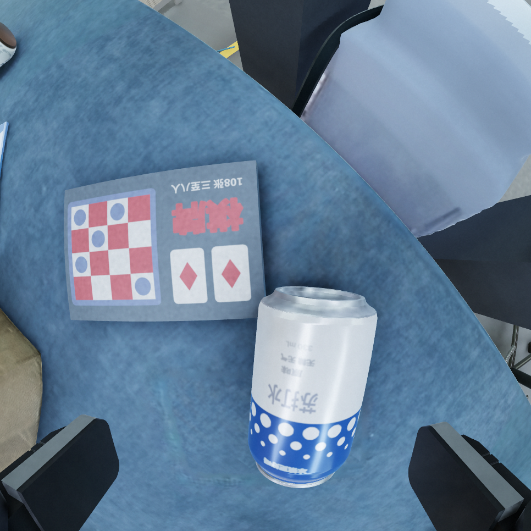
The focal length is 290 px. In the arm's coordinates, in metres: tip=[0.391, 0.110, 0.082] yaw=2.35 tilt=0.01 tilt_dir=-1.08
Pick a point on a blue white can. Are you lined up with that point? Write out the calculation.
Blue white can: at (291, 374)
Where the gripper would land: (268, 367)
Gap right in the image ≈ 0.011 m
Gap up in the image ≈ 0.000 m
Image right, in the arm's axes = (cos(yaw), sin(yaw)) = (cos(2.35), sin(2.35)) = (-0.703, 0.711)
Image up, in the arm's axes = (-sin(yaw), cos(yaw)) = (-0.711, -0.703)
Move = gap right × image right + gap up × image up = 0.011 × (-0.703, 0.711) + 0.000 × (-0.711, -0.703) = (-0.008, 0.008) m
Target = tip + move = (0.391, 0.110) + (-0.008, 0.008) = (0.383, 0.118) m
Distance to move = √((-0.008)² + 0.008²) = 0.011 m
Lined up (within 0.02 m)? 0.011 < 0.02, so yes
